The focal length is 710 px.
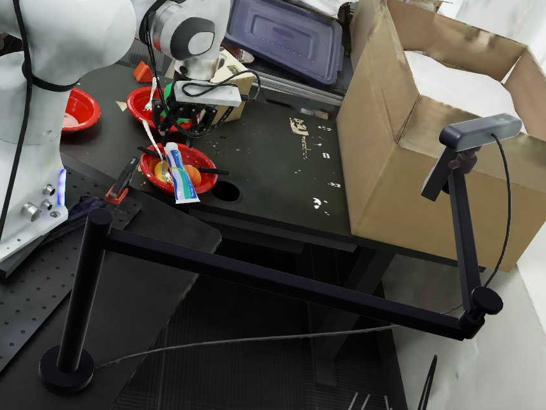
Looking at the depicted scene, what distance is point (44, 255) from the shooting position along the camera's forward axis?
3.572 feet

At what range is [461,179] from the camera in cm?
107.5

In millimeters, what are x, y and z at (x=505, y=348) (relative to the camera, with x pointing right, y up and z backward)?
(582, -359, -1758)

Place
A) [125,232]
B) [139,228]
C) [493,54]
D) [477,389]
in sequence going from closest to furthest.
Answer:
1. [125,232]
2. [139,228]
3. [477,389]
4. [493,54]

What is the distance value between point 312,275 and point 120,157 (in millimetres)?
1189

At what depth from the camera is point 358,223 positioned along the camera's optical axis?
166.8 centimetres

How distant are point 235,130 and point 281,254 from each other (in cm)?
91.1

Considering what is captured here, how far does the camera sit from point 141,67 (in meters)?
1.893

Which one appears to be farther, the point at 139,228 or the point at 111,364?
the point at 139,228

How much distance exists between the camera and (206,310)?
2.357 meters

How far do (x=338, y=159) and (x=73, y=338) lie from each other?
3.767 ft

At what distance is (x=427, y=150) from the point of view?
153.8 cm

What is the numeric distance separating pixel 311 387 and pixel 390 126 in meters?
1.025

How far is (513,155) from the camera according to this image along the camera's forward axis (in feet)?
5.070

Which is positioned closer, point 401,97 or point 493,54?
point 401,97

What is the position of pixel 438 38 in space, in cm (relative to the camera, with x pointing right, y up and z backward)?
(45.2, 45.4, -191.7)

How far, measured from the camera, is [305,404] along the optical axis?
86.65 inches
